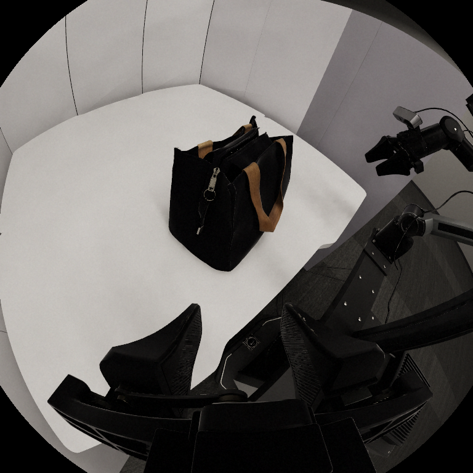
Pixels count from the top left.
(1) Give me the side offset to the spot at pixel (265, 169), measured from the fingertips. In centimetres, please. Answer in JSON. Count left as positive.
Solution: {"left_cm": -4.8}
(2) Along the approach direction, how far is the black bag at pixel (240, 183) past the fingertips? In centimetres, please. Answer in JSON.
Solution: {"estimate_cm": 14.5}
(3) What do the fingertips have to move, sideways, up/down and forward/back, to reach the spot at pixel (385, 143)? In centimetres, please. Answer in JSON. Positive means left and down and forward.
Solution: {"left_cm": -31.4, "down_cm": -20.9, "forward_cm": 21.8}
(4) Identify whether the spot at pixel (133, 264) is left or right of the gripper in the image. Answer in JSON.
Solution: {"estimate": "left"}
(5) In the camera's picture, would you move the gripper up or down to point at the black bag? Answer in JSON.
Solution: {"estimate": "up"}
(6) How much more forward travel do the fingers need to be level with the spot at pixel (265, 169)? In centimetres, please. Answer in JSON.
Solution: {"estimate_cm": 22.5}
